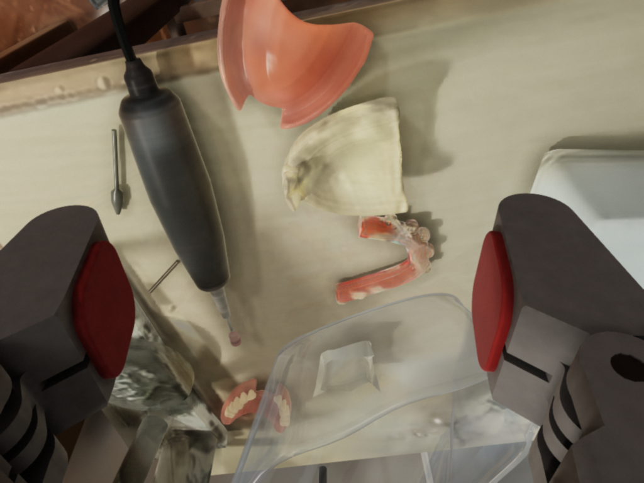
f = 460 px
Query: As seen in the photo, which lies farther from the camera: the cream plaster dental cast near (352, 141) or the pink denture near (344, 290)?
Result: The pink denture
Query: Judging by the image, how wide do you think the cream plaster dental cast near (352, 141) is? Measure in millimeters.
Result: About 54 millimeters
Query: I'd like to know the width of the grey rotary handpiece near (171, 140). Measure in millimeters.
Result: About 29 millimeters
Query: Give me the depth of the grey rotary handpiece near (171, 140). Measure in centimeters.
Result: About 20 centimeters
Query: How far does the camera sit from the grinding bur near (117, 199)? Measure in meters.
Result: About 0.24 meters
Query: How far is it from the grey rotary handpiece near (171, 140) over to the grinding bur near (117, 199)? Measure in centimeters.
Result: About 6 centimeters
